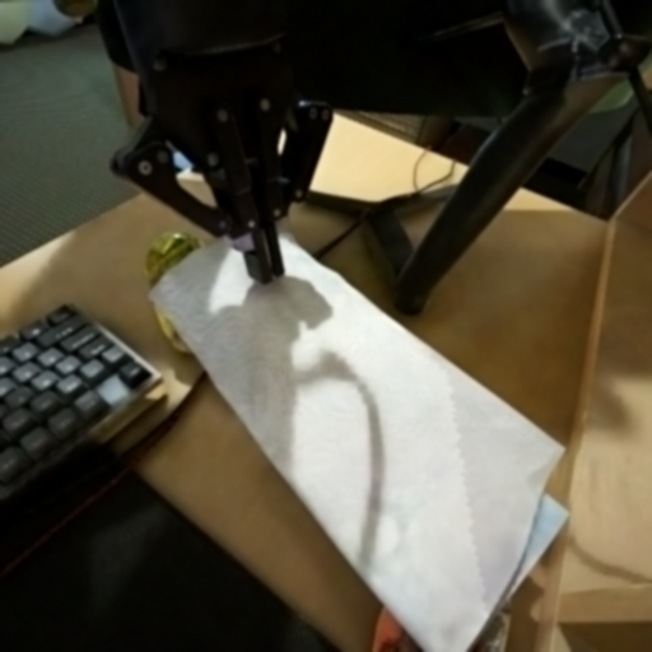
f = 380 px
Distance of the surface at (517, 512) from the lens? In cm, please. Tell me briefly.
Estimated at 22.3 cm.

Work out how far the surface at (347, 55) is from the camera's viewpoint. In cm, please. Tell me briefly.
I'd estimate 41.5 cm.

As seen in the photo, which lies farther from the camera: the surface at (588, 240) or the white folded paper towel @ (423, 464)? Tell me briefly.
I'd go with the surface at (588, 240).

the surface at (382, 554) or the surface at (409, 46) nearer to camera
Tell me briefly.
Closer: the surface at (382, 554)

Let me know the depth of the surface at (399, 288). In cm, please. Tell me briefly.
Roughly 42.1 cm.

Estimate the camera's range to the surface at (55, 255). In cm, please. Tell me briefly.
Looks like 42.3 cm.

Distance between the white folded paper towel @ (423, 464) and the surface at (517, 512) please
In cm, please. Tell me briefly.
Estimated: 6.0 cm.

